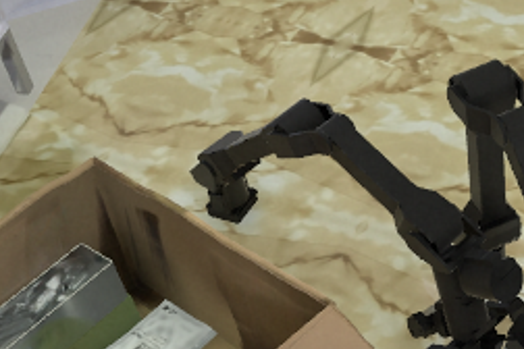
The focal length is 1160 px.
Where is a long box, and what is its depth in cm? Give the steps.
Location: (25, 320)
Opposite edges: (19, 290), (68, 347)
Span in pixels = sqrt((68 - 19)^2 + (347 - 290)^2) = 75 px
Physical span: about 10.2 cm
Distance from the camera = focal length * physical span / span in pixels = 1160 * 10.2 / 75 = 157.8 cm
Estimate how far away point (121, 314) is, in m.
1.68
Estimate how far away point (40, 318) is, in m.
1.56
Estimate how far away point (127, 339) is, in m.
1.67
